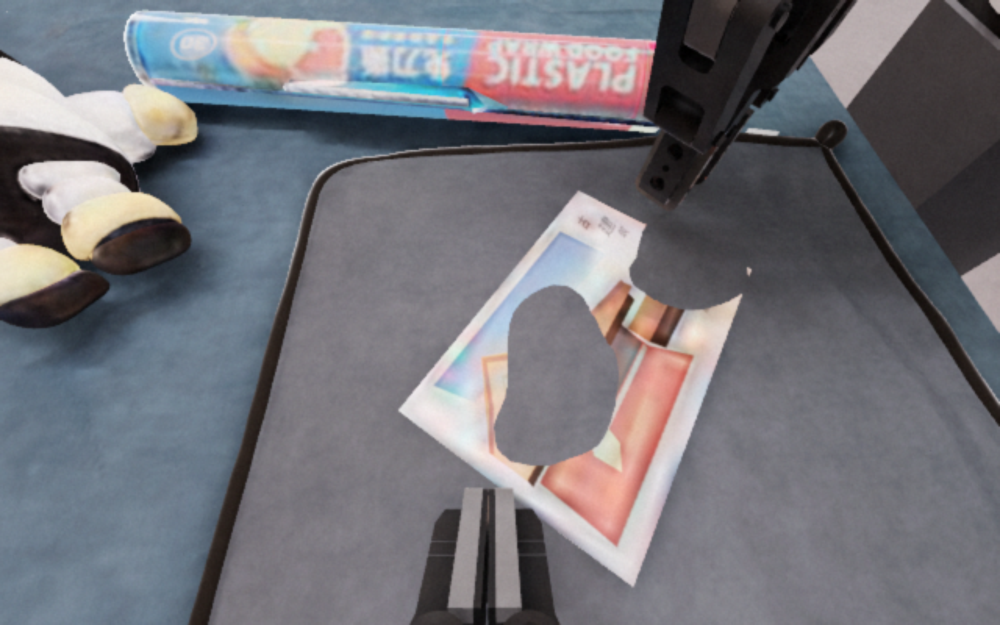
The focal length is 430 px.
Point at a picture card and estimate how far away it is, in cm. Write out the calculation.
Position in the image: (660, 416)
Endpoints: (493, 295), (687, 441)
Size in the image = √((687 − 493)² + (441 − 295)²) = 243 px
Real size ≈ 9.5 cm
Distance from the camera = focal length × real size / size in the image = 430 × 9.5 / 243 = 16.8 cm
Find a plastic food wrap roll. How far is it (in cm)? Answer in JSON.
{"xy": [416, 61], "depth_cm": 22.1}
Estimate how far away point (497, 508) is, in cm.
10.9
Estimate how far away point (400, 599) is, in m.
0.132
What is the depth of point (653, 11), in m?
0.324
